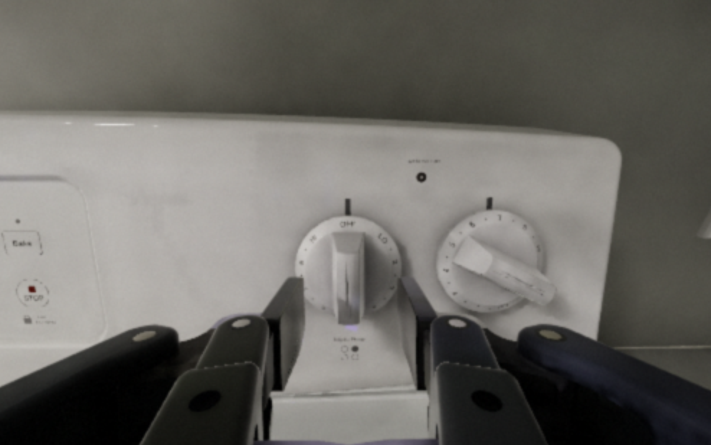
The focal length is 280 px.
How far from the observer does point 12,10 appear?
7.78 inches

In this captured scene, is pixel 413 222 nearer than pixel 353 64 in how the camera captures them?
Yes

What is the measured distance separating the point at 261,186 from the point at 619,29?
282 mm

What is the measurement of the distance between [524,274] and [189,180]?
0.521ft

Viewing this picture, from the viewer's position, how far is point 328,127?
0.452ft

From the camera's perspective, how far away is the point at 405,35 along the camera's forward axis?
209 mm

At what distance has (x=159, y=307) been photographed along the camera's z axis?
0.150m

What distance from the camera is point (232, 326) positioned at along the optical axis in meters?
0.067

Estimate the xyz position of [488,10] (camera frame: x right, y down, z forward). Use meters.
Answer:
(0.096, -0.153, 0.203)

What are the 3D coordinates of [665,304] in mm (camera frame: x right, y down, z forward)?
(352, 93, 325)

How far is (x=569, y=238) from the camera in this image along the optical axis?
14.8 centimetres

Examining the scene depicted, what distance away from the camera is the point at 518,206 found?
14.5 cm

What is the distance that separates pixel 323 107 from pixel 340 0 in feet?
0.235

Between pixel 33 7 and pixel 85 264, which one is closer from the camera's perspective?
pixel 85 264

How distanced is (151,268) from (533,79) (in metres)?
0.291

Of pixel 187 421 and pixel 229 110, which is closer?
pixel 187 421

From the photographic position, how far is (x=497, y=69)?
220 millimetres
